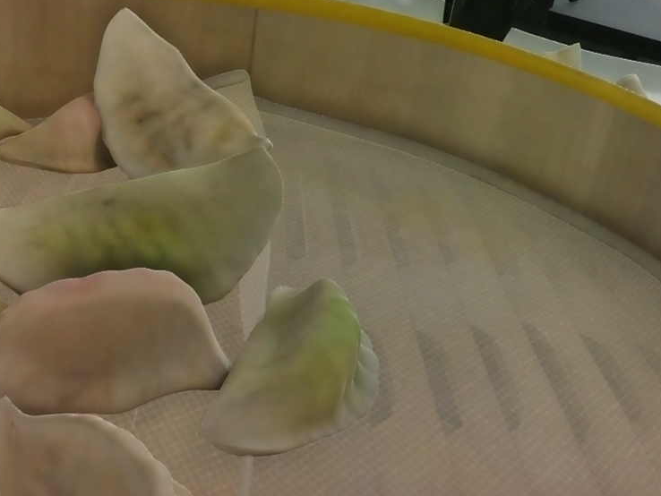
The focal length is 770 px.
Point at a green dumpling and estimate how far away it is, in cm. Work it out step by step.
Position in the image: (287, 363)
Opposite edges: (260, 456), (348, 300)
Size in the image = sqrt((348 - 260)^2 + (456 - 300)^2) = 179 px
True size: about 3.2 cm
Depth = focal length * true size / size in the image = 770 * 3.2 / 179 = 13.8 cm
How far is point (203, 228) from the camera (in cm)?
16.3
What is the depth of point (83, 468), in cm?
9.9
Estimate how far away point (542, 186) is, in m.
0.246
